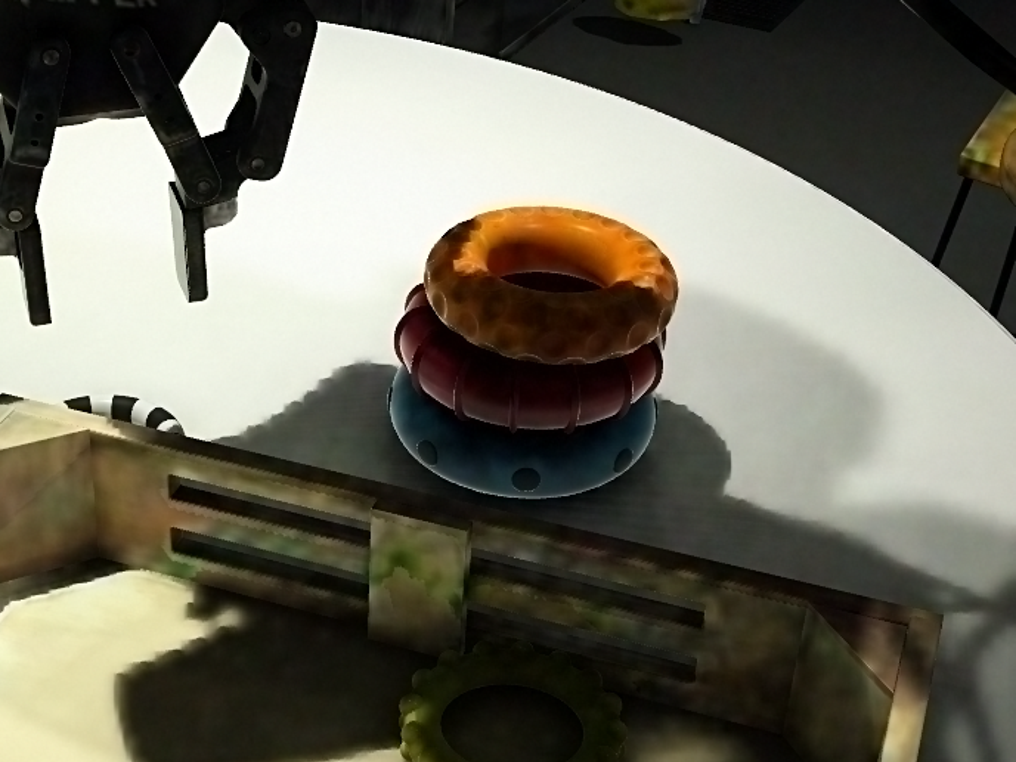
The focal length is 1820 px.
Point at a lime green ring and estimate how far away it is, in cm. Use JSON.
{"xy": [436, 750], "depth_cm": 51.5}
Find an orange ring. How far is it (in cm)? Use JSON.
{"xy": [585, 333], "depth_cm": 60.2}
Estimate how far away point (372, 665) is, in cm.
56.3
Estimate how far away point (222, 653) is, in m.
0.565
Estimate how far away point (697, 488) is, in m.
0.657
